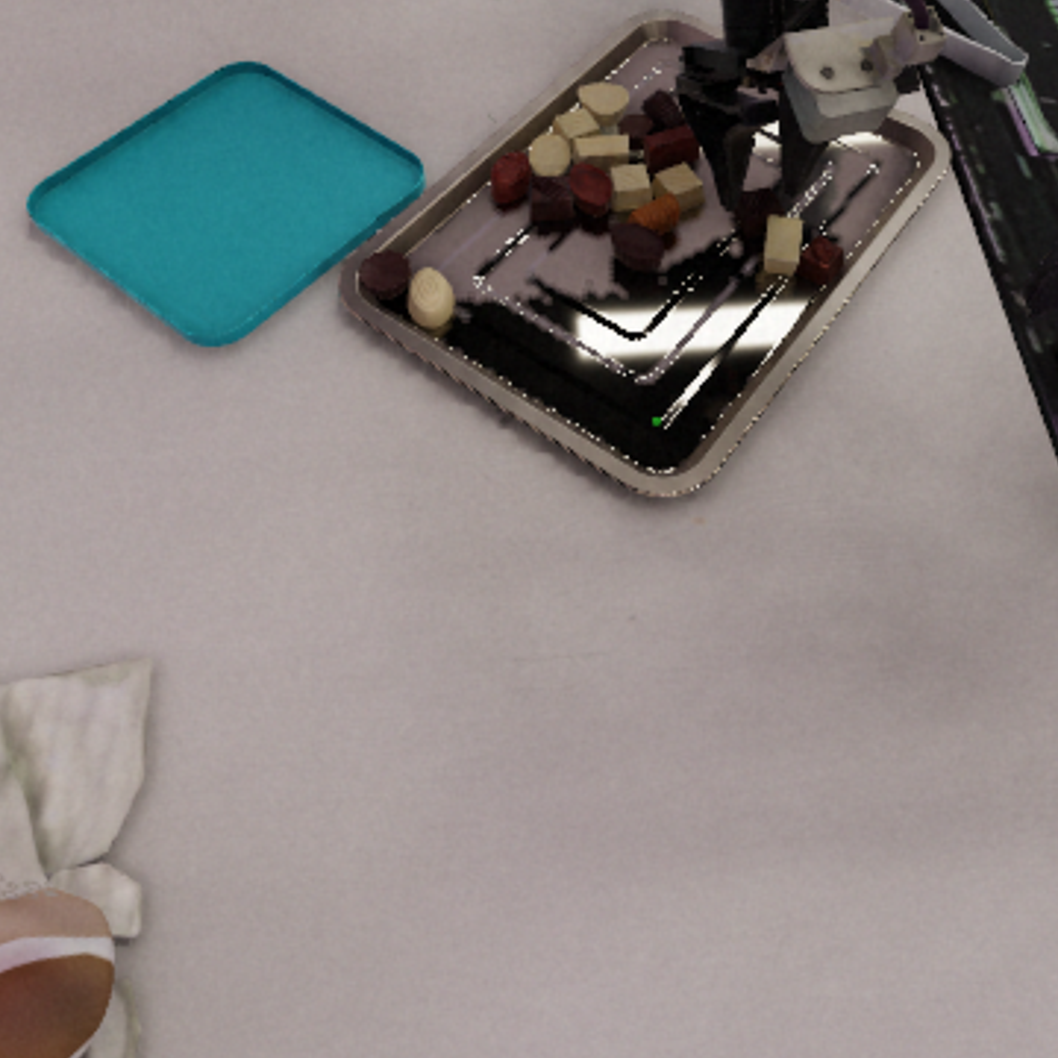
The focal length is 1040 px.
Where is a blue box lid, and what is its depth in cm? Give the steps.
Pixel: (242, 136)
Edge pixels: (112, 284), (335, 105)
Size in pixels = √((335 - 112)² + (284 - 105)²) = 286 px
Real size ≈ 19.0 cm
Distance = focal length · real size / size in pixels = 1040 · 19.0 / 286 = 69.1 cm
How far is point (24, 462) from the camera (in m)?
0.552
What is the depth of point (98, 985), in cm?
38.1
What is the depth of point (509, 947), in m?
0.431
